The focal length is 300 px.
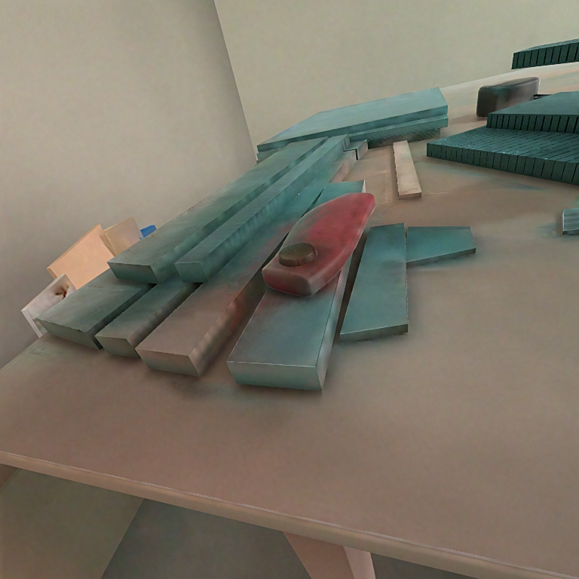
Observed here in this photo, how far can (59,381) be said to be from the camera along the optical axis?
180mm

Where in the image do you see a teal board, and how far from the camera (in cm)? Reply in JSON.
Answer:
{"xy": [429, 99], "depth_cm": 54.5}

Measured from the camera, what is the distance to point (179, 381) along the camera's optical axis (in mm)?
157

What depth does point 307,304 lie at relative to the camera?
0.523ft

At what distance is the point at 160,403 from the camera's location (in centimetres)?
14.8

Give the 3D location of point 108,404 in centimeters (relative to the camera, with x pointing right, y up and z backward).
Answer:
(-9.3, -5.9, -15.6)

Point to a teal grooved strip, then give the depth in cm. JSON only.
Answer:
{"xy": [540, 53], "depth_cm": 32.4}

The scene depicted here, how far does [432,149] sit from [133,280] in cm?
36.9

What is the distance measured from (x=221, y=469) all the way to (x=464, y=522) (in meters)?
0.081

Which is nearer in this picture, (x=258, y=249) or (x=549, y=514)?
(x=549, y=514)

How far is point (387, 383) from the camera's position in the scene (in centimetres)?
13.0

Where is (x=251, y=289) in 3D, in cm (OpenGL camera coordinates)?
(-2.5, 0.0, -19.7)

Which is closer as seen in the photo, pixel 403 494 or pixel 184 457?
pixel 403 494

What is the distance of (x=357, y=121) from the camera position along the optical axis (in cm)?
52.0

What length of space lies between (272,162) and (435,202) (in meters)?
0.231

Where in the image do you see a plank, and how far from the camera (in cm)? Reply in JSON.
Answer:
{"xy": [225, 292], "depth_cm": 18.8}

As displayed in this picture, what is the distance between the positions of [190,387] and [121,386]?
0.044 m

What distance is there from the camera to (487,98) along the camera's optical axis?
0.474m

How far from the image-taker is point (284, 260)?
0.168 meters

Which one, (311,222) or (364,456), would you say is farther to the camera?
(311,222)

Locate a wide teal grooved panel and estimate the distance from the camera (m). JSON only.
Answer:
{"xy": [556, 153], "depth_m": 0.256}
